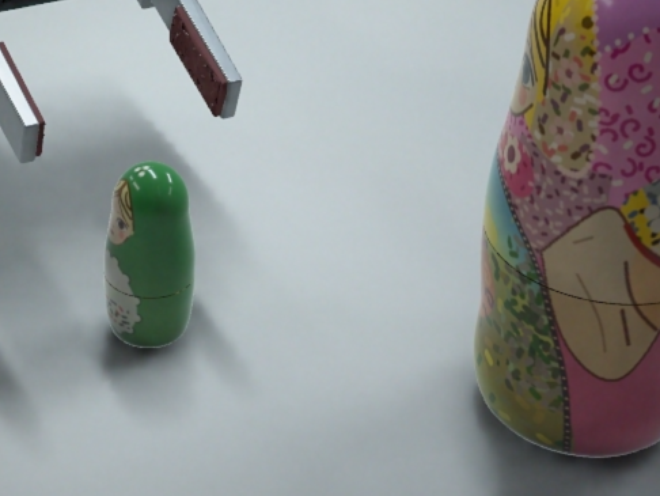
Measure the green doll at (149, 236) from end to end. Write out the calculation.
Real size ~ 4.6 cm
Endpoints: (149, 161), (149, 297)
Apparent size = 297 - 161 = 136 px
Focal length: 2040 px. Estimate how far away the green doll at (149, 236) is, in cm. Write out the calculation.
Depth = focal length * real size / apparent size = 2040 * 4.6 / 136 = 69.0 cm
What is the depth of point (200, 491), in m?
0.643
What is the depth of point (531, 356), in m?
0.643
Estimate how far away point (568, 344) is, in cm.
63.1
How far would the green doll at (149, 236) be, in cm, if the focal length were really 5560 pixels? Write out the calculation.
Depth = focal length * real size / apparent size = 5560 * 4.6 / 136 = 188.1 cm
